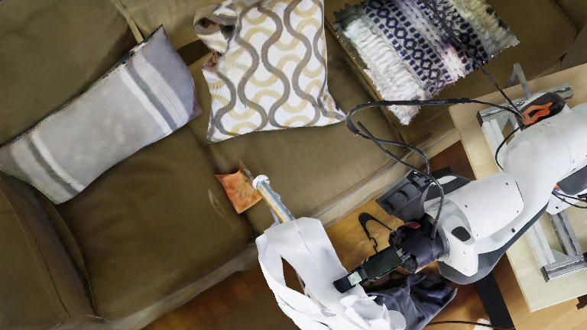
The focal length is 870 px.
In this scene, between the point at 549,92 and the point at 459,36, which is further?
the point at 459,36

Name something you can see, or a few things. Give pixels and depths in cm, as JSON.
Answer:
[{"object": "clothes hanging rack", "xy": [281, 214], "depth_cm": 146.8}, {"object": "wave pattern pillow", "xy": [258, 89], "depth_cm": 264.6}, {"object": "grey striped pillow", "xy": [143, 114], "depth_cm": 268.0}, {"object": "white cloth", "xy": [278, 237], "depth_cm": 130.5}, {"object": "black hanger", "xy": [363, 218], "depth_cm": 313.5}]

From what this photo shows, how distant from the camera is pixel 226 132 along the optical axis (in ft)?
8.919

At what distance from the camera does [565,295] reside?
7.521ft

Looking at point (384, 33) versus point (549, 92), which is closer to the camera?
point (549, 92)

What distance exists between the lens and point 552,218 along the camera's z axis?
2326 mm

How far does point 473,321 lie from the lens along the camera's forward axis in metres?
2.997

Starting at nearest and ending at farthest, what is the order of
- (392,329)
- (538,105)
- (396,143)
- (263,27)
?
(396,143) → (392,329) → (538,105) → (263,27)

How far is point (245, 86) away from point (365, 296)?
56.69 inches

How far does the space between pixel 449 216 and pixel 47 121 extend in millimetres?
1632

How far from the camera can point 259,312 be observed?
10.004 ft

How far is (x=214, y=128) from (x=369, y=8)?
62.1 centimetres

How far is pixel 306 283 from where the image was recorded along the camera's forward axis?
1279 mm

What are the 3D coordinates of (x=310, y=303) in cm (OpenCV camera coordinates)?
(2.6, 21.0, 131.1)

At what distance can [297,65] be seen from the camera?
2.650 m

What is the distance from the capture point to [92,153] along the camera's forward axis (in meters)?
2.699

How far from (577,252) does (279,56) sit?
1.030 metres

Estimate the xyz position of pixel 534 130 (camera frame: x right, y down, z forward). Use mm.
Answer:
(437, -63, 1570)
